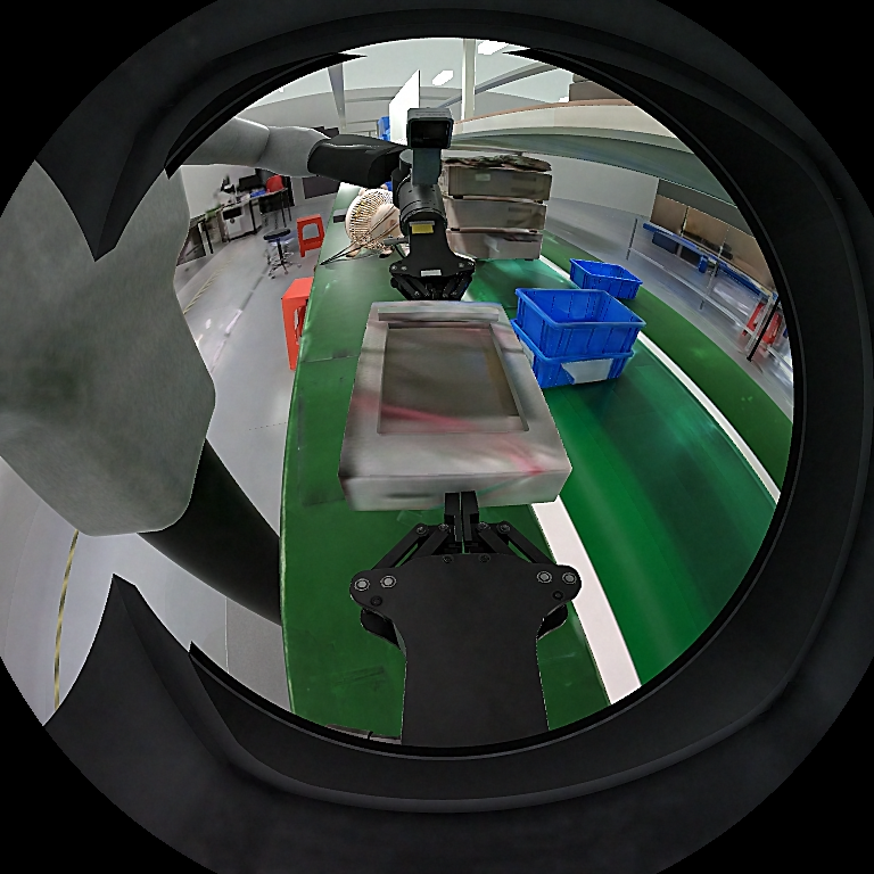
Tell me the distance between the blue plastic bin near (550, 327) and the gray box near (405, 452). about 378mm
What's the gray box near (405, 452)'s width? about 121mm
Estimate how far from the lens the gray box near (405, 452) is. about 173mm
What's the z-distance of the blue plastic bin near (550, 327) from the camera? about 458mm
